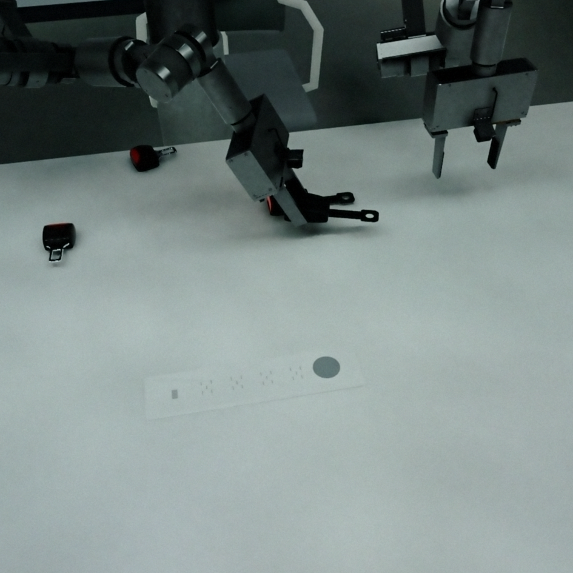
Q1. Can you tell how far the seat belt tongue seen at column 59, row 236 is from the camera?
A1. Approx. 111 centimetres

Q2. Which is closer: the surface at column 16, row 85, the surface at column 538, row 483?
A2. The surface at column 538, row 483

Q3. How much extra distance from the camera does the surface at column 490, row 223 have compared with the surface at column 190, row 45?
A3. Approx. 26 centimetres

Q4. what is distance of the surface at column 196, row 127 to the camera
A4. Approx. 144 centimetres

Q5. I'd like the distance from the camera to the surface at column 100, row 396.
A5. Approx. 91 centimetres

Q6. Tell me the distance from the viewpoint to the surface at column 472, row 67.
A6. Approx. 101 centimetres

